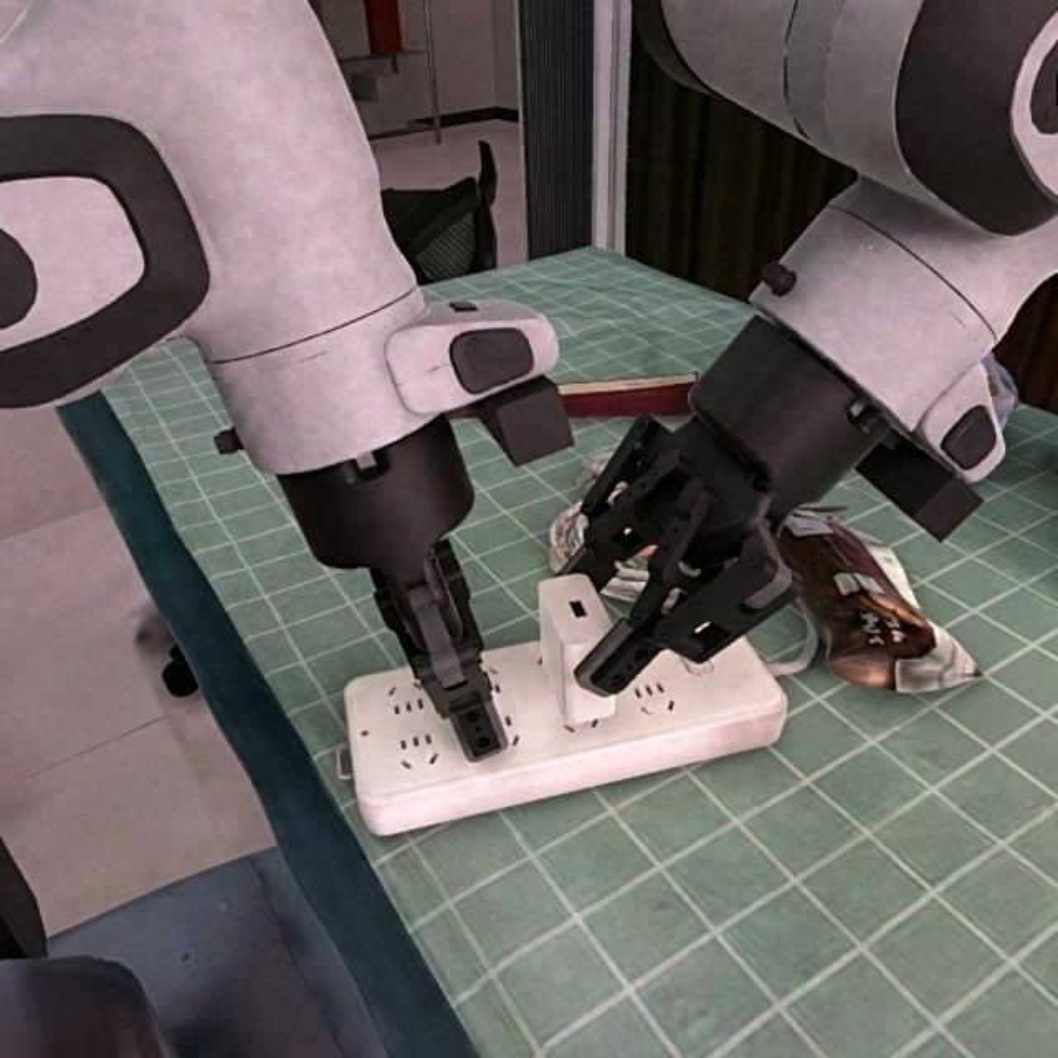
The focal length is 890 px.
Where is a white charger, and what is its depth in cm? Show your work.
Position in the image: (572, 624)
Opposite edges: (573, 574), (581, 722)
Apparent size = sqrt((581 - 573)^2 + (722 - 574)^2) = 148 px
Physical size: about 7.1 cm
Depth = focal length * physical size / apparent size = 890 * 7.1 / 148 = 42.7 cm
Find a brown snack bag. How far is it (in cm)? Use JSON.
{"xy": [891, 624], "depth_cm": 50.3}
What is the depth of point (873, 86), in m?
0.26
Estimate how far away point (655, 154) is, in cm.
123.7
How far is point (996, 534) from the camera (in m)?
0.63
